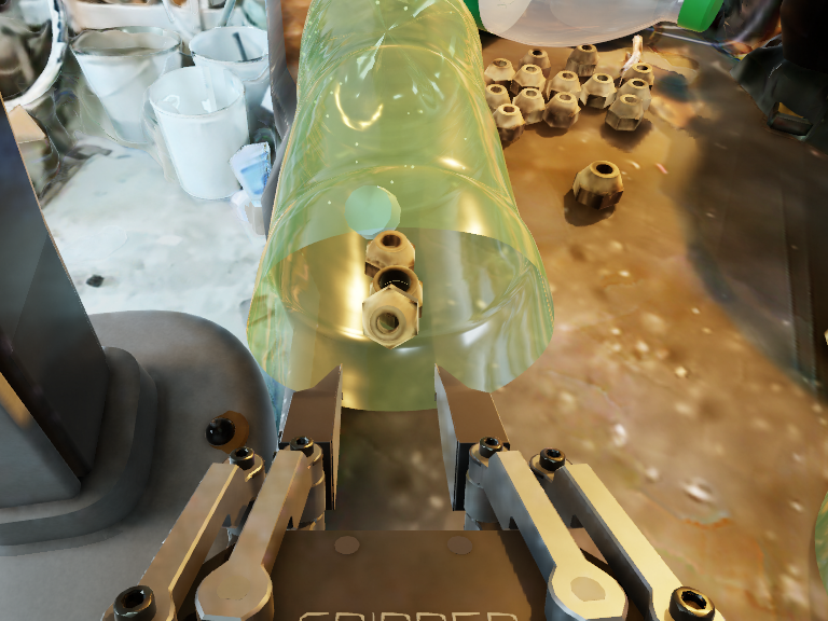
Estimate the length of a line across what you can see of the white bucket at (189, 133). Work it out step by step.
True span ≈ 33.8 cm
Opposite edges: (193, 65), (208, 199)
Span in pixels = √((208 - 193)² + (199 - 65)²) = 135 px
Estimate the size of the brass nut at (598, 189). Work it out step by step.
True span ≈ 2.5 cm
Opposite edges: (590, 165), (604, 207)
Span in pixels = √((604 - 590)² + (207 - 165)²) = 44 px
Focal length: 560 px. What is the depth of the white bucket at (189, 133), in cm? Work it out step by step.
Distance = focal length · true span / span in pixels = 560 · 33.8 / 135 = 140.2 cm
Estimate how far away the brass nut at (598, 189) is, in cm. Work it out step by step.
Distance = focal length · true span / span in pixels = 560 · 2.5 / 44 = 31.8 cm
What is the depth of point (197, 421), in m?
0.791
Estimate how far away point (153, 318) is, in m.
0.918
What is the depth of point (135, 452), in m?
0.699
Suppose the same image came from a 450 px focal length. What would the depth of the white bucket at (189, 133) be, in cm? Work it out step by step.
Distance = focal length · true span / span in pixels = 450 · 33.8 / 135 = 112.7 cm
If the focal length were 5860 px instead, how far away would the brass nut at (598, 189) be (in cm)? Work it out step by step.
Distance = focal length · true span / span in pixels = 5860 · 2.5 / 44 = 333.0 cm
